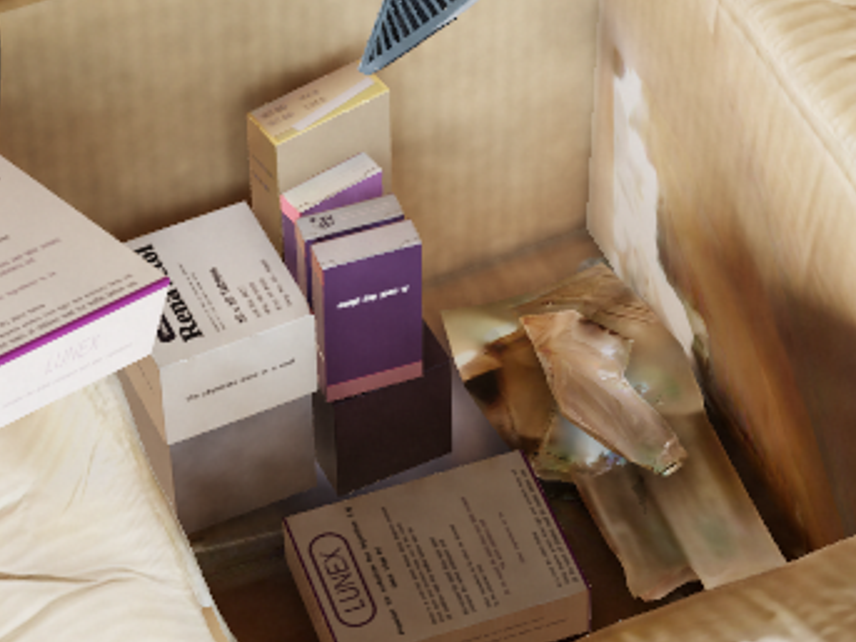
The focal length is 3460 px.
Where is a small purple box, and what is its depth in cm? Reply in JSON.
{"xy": [350, 308], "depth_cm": 129.8}
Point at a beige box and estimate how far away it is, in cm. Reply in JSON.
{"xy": [358, 106], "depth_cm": 130.3}
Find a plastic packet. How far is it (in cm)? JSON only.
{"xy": [602, 403], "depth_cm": 137.2}
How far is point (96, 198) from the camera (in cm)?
133.3
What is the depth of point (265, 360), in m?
1.305
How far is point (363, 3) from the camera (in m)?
1.325
